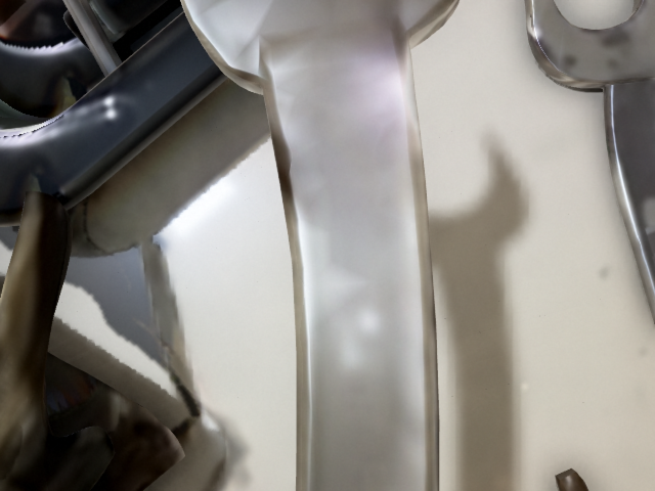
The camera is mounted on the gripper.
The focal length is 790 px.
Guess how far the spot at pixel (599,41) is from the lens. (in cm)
19.0 cm.

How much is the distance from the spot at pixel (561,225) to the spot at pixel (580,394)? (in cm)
4.2 cm.

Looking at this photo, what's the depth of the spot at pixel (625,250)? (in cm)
19.4 cm.

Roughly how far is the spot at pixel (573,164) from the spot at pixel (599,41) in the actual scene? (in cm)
3.0 cm.

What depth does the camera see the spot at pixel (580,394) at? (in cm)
19.2 cm.

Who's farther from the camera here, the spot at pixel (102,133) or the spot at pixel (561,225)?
The spot at pixel (561,225).

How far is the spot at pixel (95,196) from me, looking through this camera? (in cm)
20.1 cm.

